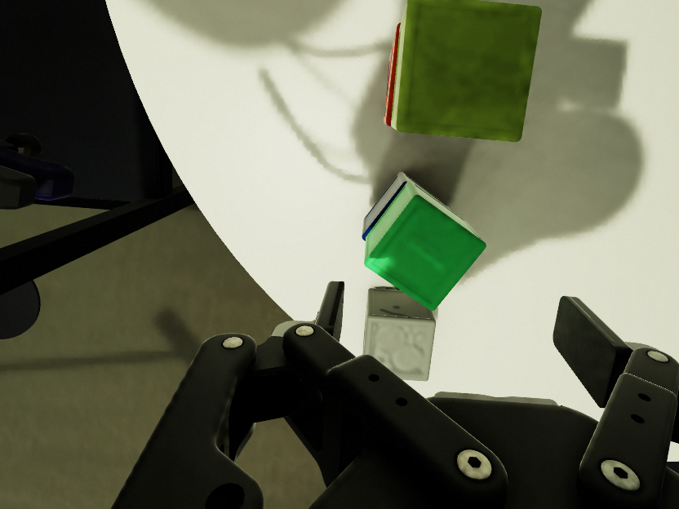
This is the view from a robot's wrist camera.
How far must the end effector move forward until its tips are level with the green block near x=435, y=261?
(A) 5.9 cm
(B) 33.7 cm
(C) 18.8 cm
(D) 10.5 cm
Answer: (A) 5.9 cm
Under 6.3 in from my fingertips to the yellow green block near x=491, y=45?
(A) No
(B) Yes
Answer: (B) Yes
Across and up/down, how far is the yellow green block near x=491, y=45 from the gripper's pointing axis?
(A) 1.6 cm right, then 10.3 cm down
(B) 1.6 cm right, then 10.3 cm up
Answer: (B) 1.6 cm right, then 10.3 cm up
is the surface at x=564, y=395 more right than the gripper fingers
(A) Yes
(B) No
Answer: (A) Yes
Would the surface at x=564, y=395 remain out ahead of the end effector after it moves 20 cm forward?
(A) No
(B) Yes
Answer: (A) No
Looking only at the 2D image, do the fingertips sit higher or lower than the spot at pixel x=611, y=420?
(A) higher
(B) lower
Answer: (A) higher
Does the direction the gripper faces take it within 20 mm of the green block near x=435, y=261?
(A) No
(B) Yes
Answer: (B) Yes
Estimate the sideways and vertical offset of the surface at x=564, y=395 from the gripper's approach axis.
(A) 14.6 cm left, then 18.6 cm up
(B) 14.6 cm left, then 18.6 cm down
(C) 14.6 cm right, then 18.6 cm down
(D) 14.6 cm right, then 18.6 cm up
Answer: (C) 14.6 cm right, then 18.6 cm down
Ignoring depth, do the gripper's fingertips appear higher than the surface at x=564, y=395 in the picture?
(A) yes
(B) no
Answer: (A) yes
